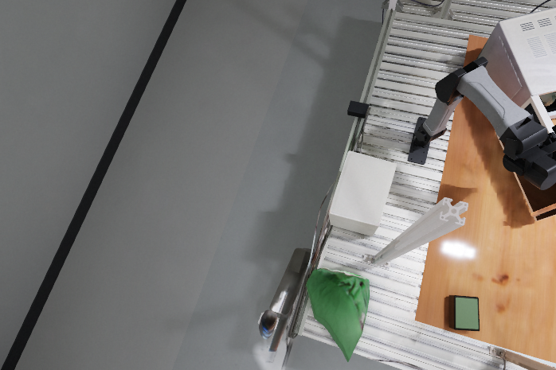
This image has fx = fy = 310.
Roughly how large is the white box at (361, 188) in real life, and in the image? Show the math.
Actual size ≈ 28.6 cm
Edge pixels: (350, 230), (371, 156)
Size in the image = sqrt((371 - 350)^2 + (230 - 156)^2) = 77 px
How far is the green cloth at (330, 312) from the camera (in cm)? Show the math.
Actual size ≈ 18.5 cm
Edge pixels: (312, 309), (364, 320)
Size in the image = sqrt((364 - 312)^2 + (320 - 309)^2) = 53 px
Distance = focal length * actual size / size in the image = 310 * 18.5 / 53 = 108.2 cm
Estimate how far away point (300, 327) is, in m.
1.139
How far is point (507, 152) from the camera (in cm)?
78.0
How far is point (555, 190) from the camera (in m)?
0.977
